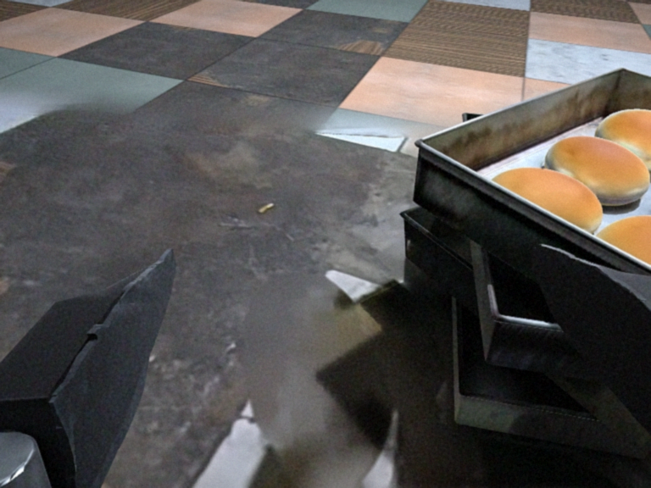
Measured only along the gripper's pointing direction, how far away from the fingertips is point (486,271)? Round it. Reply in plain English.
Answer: Looking down the gripper's axis, the fingertips are behind point (486,271) by 10 inches.
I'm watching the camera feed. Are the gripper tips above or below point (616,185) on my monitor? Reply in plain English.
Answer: In the image, the gripper tips are below point (616,185).
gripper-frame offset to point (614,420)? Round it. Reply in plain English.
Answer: The hand-frame displacement from the fingertips to point (614,420) is 11 inches right, 11 inches down and 8 inches forward.
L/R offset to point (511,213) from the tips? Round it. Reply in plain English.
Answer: Measured left/right from the fingertips, point (511,213) sits 6 inches right.
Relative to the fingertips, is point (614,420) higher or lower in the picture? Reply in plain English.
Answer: Point (614,420) is lower in the picture.
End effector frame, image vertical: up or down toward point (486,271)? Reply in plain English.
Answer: To face point (486,271) head-on, the arm should shift in its camera frame down.
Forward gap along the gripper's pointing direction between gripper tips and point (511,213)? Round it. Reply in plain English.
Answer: Looking down the gripper's axis, the fingertips are behind point (511,213) by 10 inches.
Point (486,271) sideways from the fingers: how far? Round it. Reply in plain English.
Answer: To be in line with point (486,271), the fingertips should slide 6 inches right.
